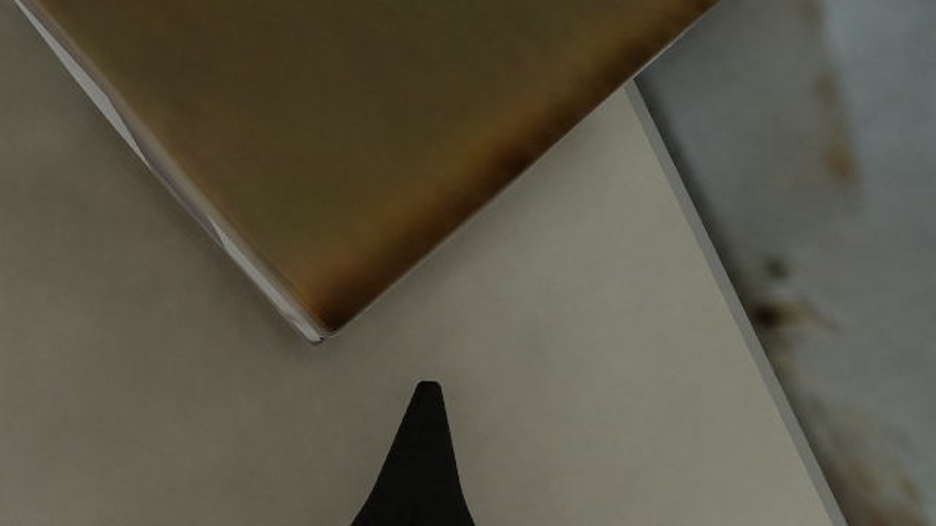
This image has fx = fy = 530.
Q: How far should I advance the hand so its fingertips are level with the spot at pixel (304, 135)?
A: 1.7 centimetres.
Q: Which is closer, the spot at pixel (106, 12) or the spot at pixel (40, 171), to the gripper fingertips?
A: The spot at pixel (106, 12).
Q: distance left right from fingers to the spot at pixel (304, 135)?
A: Left: 2.1 centimetres.
